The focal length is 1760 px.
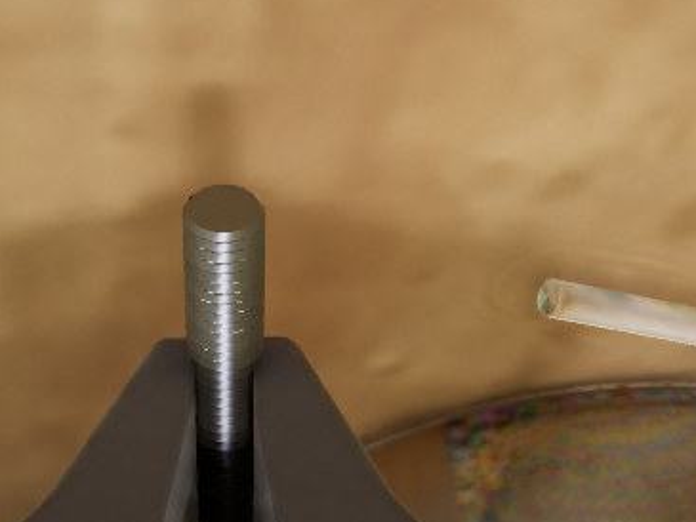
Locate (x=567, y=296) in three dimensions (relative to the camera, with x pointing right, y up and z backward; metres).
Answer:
(0.029, -0.005, -0.236)

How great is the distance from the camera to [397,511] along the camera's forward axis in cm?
10.3

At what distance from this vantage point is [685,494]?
25.8cm

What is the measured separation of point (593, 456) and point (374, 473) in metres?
0.15

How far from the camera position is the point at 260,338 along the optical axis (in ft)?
0.42

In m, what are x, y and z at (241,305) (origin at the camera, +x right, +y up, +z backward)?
(-0.008, -0.003, -0.125)

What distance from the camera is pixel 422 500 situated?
0.857ft

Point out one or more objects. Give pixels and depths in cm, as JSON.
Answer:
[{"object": "thin tube", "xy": [588, 303], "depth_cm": 23.7}]

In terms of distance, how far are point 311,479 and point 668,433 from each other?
163 millimetres

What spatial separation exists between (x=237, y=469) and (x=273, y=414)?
0.02 meters

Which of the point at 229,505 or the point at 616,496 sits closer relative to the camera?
the point at 229,505

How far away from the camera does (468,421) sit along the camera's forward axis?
264 mm

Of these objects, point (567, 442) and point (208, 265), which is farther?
point (567, 442)

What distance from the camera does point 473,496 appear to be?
0.849 feet

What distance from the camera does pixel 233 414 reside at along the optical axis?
132 mm

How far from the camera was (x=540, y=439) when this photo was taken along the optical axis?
0.855 feet
